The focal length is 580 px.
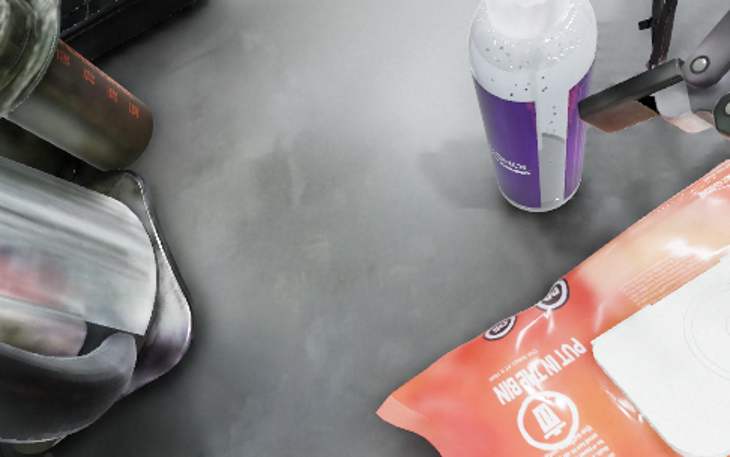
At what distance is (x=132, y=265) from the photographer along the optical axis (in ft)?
1.179

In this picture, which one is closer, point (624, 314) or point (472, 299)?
point (624, 314)

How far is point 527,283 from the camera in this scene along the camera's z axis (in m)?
0.329

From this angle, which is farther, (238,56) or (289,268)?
(238,56)

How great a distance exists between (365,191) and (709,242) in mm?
193

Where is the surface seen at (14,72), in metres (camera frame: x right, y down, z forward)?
(-0.203, -0.090, 0.330)

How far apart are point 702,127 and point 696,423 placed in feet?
0.379

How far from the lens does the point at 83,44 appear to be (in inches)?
17.94

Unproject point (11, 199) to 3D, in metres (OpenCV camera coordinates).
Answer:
(-0.182, -0.015, 0.292)

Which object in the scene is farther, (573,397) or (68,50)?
(68,50)

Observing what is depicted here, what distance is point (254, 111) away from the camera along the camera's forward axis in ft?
1.386

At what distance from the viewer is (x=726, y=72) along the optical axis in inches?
6.97

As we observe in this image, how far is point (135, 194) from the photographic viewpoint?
0.413 meters

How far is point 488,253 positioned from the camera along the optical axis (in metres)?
0.340

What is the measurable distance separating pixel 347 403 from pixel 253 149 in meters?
0.189

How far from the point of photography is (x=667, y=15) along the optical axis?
10.47 inches

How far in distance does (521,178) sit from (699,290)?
0.304 feet
